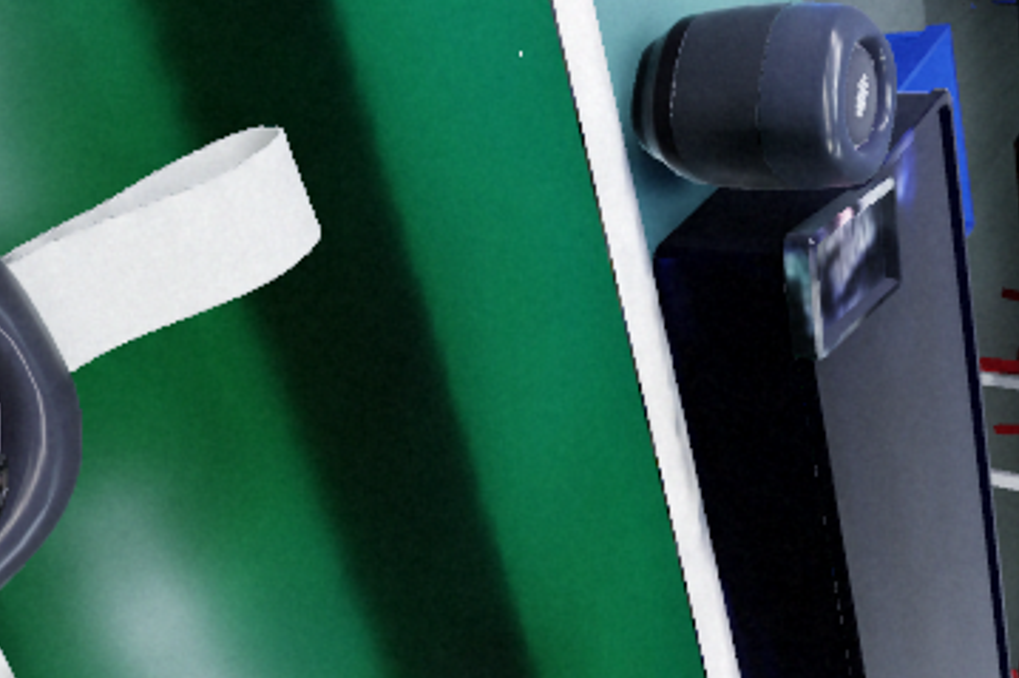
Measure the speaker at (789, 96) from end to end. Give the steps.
Actual span ≈ 16.3 cm
Edges: (633, 96), (896, 96)
Span in pixels = 896 - 633 = 263 px
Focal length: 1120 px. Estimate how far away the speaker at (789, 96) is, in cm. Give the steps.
Depth = focal length · actual span / span in pixels = 1120 · 16.3 / 263 = 69.4 cm
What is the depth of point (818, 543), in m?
0.792
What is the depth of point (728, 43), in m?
0.690
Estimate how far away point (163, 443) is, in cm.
48.6
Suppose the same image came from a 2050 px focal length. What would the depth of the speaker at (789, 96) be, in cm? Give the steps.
Depth = focal length · actual span / span in pixels = 2050 · 16.3 / 263 = 127.1 cm
